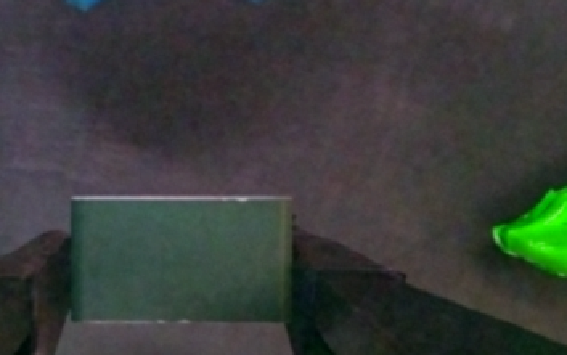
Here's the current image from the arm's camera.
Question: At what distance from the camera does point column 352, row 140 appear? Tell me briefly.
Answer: Point column 352, row 140 sits about 261 mm away.

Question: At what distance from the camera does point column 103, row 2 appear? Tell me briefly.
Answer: Point column 103, row 2 sits about 249 mm away.

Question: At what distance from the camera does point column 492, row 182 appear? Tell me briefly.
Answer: Point column 492, row 182 sits about 268 mm away.

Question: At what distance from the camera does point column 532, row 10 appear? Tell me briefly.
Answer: Point column 532, row 10 sits about 274 mm away.

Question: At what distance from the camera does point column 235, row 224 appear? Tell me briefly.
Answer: Point column 235, row 224 sits about 119 mm away.

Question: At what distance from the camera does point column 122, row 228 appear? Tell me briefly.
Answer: Point column 122, row 228 sits about 116 mm away.

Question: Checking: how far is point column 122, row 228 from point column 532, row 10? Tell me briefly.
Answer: My estimate is 205 mm.

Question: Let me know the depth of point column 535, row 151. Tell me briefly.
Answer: About 271 mm from the camera.

